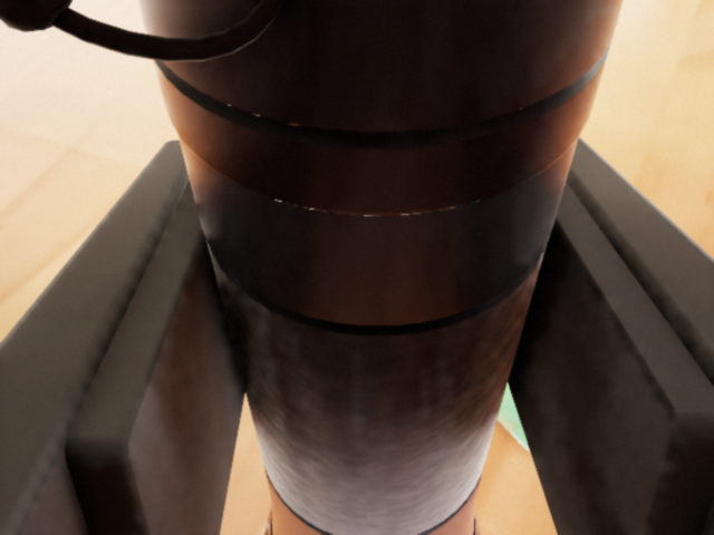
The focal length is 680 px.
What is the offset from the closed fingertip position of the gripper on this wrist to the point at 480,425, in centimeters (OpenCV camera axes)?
(0.9, 1.7, -1.4)

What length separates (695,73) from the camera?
13.36 inches

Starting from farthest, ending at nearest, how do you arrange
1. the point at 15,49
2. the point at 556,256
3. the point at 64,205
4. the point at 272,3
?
the point at 15,49
the point at 64,205
the point at 556,256
the point at 272,3

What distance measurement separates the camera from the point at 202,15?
1.17 inches

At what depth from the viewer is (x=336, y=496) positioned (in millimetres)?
64

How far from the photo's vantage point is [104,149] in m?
0.33

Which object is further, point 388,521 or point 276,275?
point 388,521

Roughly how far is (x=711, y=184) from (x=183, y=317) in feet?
0.94

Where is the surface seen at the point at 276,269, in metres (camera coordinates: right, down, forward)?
(-0.005, 0.000, 0.041)

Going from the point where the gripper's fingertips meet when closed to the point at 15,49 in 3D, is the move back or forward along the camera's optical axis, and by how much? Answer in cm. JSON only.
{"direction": "forward", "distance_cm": 32.9}

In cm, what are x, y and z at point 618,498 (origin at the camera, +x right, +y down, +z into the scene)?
(1.6, 1.4, 4.1)

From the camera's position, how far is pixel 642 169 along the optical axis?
0.29m

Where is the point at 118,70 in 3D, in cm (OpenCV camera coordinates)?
(-13.2, -10.9, 37.8)

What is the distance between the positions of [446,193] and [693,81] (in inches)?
13.80

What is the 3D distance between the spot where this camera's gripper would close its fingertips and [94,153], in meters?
0.28

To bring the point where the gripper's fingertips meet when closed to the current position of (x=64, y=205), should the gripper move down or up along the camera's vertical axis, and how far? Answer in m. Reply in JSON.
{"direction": "up", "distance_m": 0.024}

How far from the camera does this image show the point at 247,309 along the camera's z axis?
0.157ft

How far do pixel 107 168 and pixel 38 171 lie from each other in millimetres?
33

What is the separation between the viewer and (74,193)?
0.30 metres

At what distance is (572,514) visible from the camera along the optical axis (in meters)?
0.05

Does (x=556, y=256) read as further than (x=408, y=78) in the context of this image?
Yes

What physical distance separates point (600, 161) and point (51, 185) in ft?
0.97

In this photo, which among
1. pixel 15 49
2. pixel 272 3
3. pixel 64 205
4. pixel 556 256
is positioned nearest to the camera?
pixel 272 3

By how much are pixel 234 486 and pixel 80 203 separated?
0.16 metres

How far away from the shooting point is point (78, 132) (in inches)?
13.31

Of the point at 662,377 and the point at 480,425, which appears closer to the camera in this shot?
the point at 662,377
